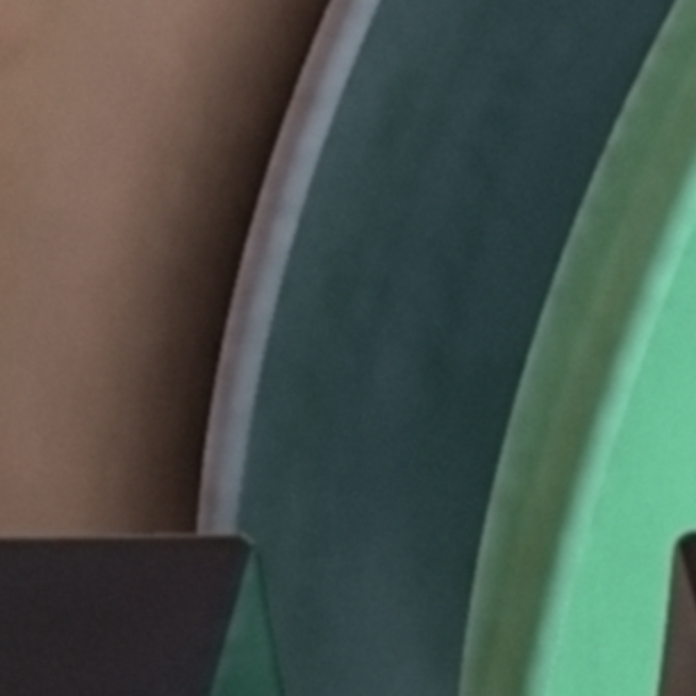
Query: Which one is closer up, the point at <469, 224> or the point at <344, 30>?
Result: the point at <344, 30>
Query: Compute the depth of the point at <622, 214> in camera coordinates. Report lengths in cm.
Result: approximately 12.0 cm
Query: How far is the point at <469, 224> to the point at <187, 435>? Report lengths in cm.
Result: approximately 4.1 cm
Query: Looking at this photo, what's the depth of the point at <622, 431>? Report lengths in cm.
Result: approximately 17.7 cm
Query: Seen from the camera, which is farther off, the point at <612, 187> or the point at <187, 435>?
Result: the point at <187, 435>
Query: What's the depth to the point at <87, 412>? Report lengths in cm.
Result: approximately 15.6 cm
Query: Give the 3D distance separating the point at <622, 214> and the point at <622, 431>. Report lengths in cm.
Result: approximately 6.1 cm
